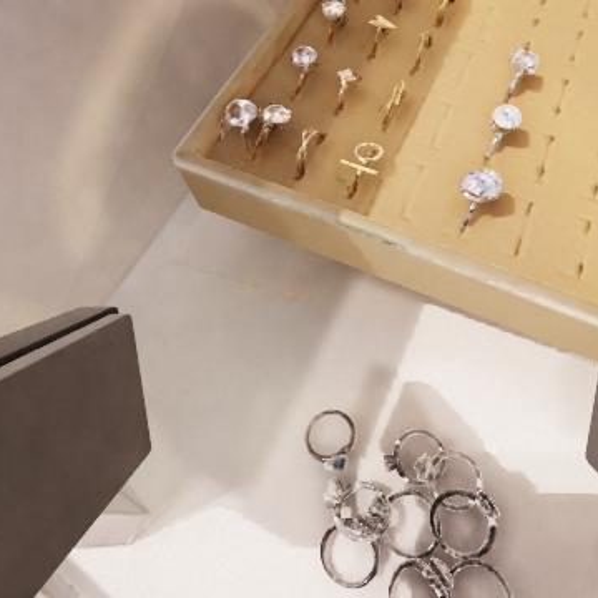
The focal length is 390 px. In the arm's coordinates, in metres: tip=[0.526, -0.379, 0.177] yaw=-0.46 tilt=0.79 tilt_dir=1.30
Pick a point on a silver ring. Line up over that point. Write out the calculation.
Silver ring: at (484, 178)
Where the gripper would land: (403, 460)
Offset right in the image ≈ 0.034 m
Offset up in the image ≈ 0.075 m
Image right, in the arm's axes = (cos(yaw), sin(yaw)) = (cos(-0.46), sin(-0.46)) = (0.896, -0.444)
Image up, in the arm's axes = (-sin(yaw), cos(yaw)) = (0.444, 0.896)
Move = offset right × image right + offset up × image up = 0.034 × (0.896, -0.444) + 0.075 × (0.444, 0.896) = (0.064, 0.052) m
Target = tip + move = (0.526, -0.379) + (0.064, 0.052) = (0.590, -0.327) m
Distance to move = √(0.064² + 0.052²) = 0.082 m
Lined up to begin with (within 0.02 m)? 0.082 ≥ 0.02, so no
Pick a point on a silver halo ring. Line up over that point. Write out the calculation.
Silver halo ring: at (525, 67)
Where the gripper would land: (403, 460)
Offset right in the image ≈ 0.059 m
Offset up in the image ≈ 0.133 m
Image right, in the arm's axes = (cos(yaw), sin(yaw)) = (cos(-0.46), sin(-0.46)) = (0.896, -0.444)
Image up, in the arm's axes = (-sin(yaw), cos(yaw)) = (0.444, 0.896)
Move = offset right × image right + offset up × image up = 0.059 × (0.896, -0.444) + 0.133 × (0.444, 0.896) = (0.112, 0.093) m
Target = tip + move = (0.526, -0.379) + (0.112, 0.093) = (0.638, -0.286) m
Distance to move = √(0.112² + 0.093²) = 0.146 m
Lined up to begin with (within 0.02 m)? 0.146 ≥ 0.02, so no
